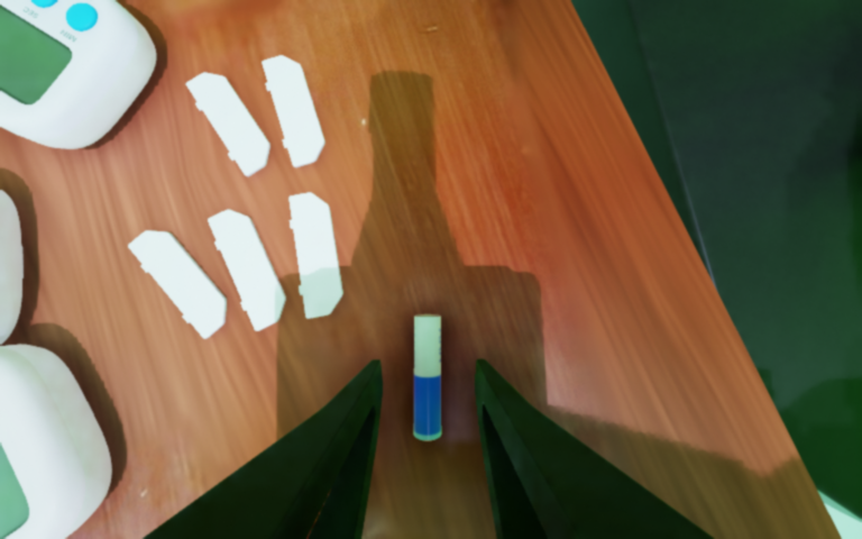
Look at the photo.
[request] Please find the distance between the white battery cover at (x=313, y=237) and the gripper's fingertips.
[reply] Roughly 7.1cm.
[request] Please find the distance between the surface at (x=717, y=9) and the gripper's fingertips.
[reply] Roughly 33.3cm.
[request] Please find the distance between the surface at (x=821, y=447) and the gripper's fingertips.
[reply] Roughly 26.9cm.
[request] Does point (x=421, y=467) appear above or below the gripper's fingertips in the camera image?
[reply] Below.
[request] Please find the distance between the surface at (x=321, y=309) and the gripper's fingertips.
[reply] Roughly 4.9cm.
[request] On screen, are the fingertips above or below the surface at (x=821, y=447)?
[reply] Above.
